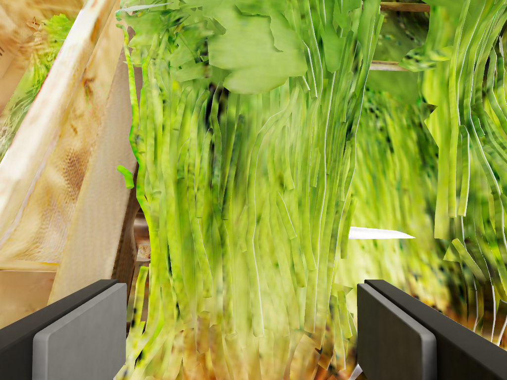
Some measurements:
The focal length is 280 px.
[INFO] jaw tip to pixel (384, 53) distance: 0.198m
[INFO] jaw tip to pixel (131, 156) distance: 0.105m
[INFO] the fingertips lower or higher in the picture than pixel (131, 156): lower
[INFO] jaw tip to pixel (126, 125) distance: 0.123m
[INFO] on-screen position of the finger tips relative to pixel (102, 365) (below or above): above
